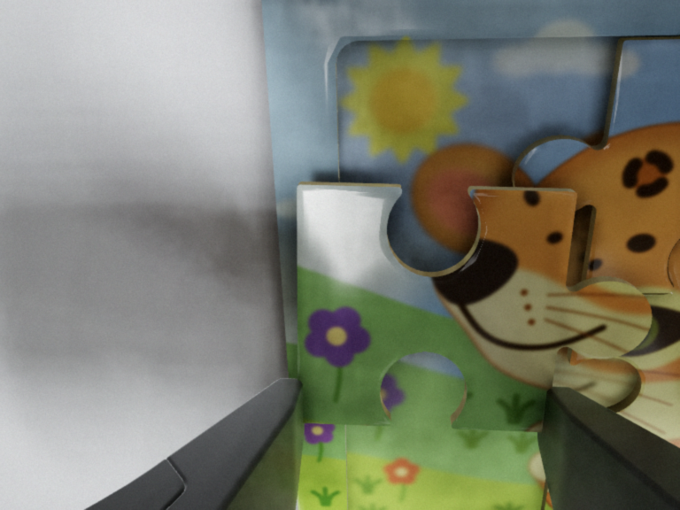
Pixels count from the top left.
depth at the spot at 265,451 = 8.1 centimetres
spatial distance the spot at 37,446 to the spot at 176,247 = 6.0 centimetres
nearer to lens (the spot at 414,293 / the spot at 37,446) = The spot at 414,293
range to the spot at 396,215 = 11.3 centimetres
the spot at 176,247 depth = 12.1 centimetres
